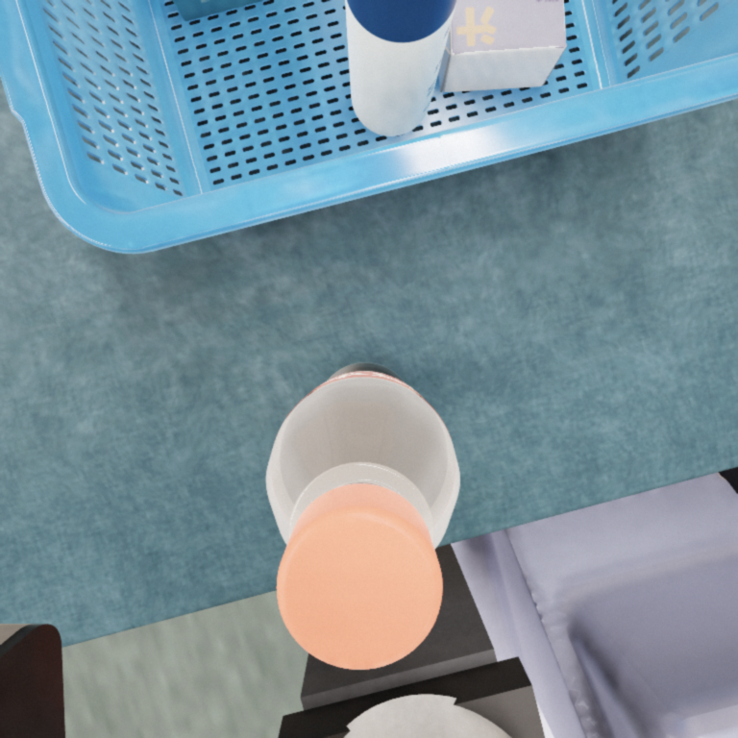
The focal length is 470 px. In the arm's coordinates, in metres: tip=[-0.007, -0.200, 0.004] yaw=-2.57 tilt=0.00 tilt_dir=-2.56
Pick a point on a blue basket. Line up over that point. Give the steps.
Blue basket: pixel (670, 81)
Going straight down, the gripper lands at: (396, 591)
Offset right in the picture ≈ 0.123 m
Offset up in the picture ≈ 0.155 m
Picture right, in the arm's axes = (cos(yaw), sin(yaw)) = (cos(-2.57), sin(-2.57)) = (-0.841, -0.541)
Picture up, in the arm's axes = (-sin(yaw), cos(yaw)) = (0.541, -0.841)
Move = offset right × picture right + offset up × picture up = 0.123 × (-0.841, -0.541) + 0.155 × (0.541, -0.841) = (-0.020, -0.197) m
Target = tip + move = (-0.007, -0.200) + (-0.020, -0.197) = (-0.027, -0.397) m
Length of the move = √((-0.020)² + (-0.197)²) = 0.198 m
Lined up before moving (within 0.02 m)? 0.198 ≥ 0.02, so no
